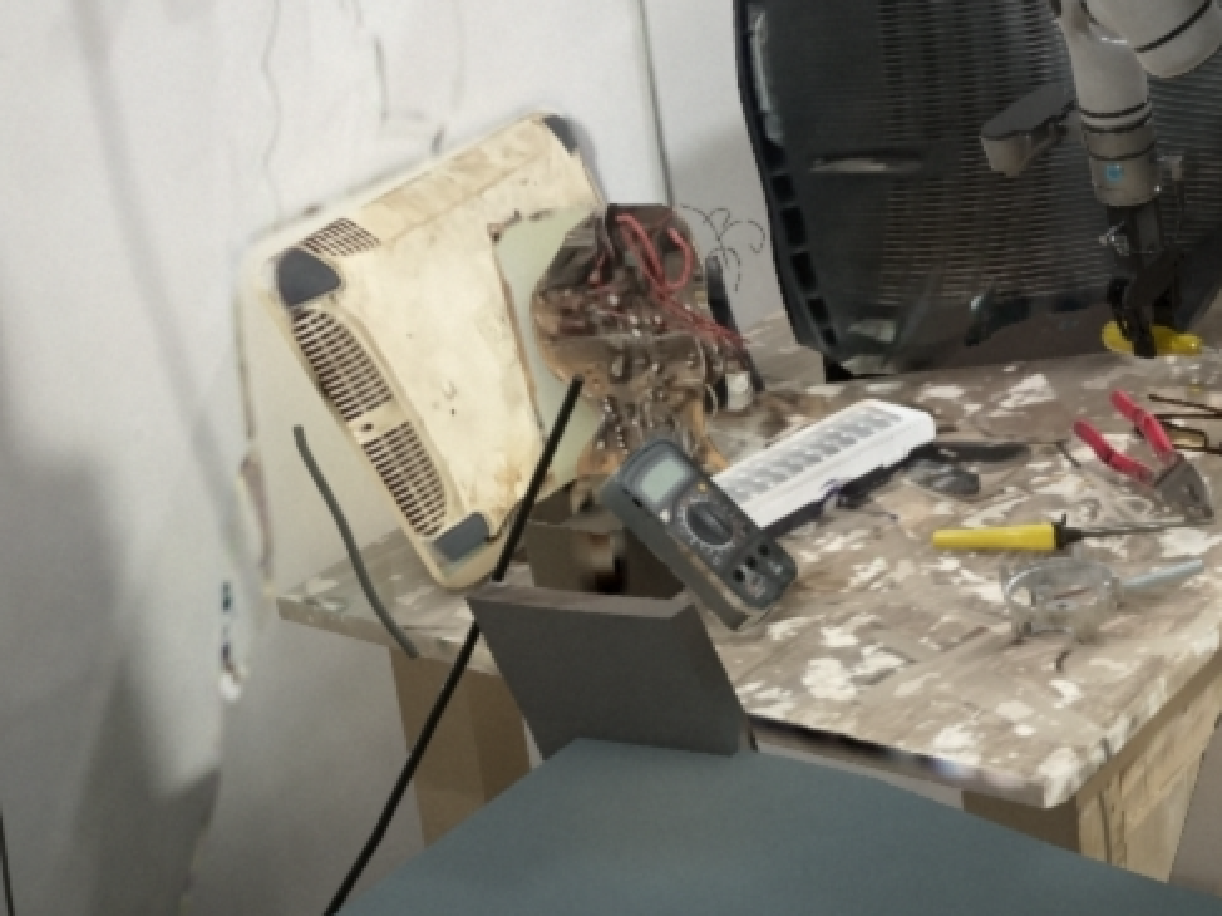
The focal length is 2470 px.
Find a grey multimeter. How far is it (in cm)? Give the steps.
Pixel: (673, 520)
Opposite edges: (626, 459), (772, 605)
Size in pixels = √((772 − 626)² + (605 − 459)²) = 206 px
Physical size ≈ 15.0 cm
Distance from the camera = focal length × physical size / size in pixels = 2470 × 15.0 / 206 = 179.9 cm
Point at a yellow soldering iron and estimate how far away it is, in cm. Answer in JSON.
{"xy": [1032, 538], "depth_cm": 186.2}
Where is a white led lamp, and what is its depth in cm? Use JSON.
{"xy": [854, 447], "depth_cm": 200.2}
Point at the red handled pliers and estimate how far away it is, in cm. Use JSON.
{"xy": [1193, 493], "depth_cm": 189.8}
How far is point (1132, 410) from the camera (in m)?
2.025
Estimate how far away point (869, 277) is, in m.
2.170
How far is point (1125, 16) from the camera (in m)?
1.726
